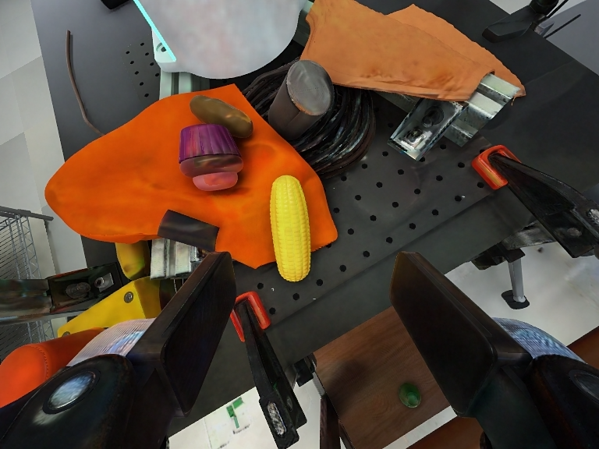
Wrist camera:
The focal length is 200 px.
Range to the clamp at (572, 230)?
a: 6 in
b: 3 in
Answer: a: 6 in
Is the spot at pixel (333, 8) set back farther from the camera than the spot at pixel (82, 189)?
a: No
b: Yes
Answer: b: Yes
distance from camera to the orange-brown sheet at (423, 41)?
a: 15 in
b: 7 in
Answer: b: 7 in
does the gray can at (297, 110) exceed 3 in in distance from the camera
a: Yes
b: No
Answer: a: Yes
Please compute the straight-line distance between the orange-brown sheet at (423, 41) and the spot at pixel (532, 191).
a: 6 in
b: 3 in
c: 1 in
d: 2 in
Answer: a: 6 in
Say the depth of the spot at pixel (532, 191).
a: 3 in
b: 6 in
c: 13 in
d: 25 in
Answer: b: 6 in
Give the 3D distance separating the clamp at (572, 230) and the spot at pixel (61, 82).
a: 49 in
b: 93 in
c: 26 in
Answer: c: 26 in
